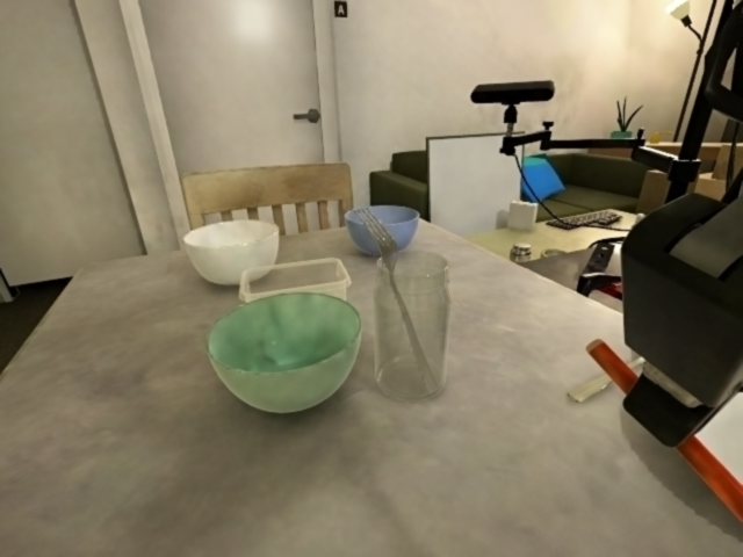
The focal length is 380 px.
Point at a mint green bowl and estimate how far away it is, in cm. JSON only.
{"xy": [305, 348], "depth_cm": 44.1}
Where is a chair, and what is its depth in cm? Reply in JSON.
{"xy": [290, 186], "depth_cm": 98.3}
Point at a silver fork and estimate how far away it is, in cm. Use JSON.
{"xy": [390, 250], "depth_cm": 36.8}
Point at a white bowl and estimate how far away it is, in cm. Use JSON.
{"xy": [225, 254], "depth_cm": 58.5}
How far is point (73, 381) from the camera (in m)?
0.423
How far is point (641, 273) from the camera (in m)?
0.082
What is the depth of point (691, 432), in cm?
13.1
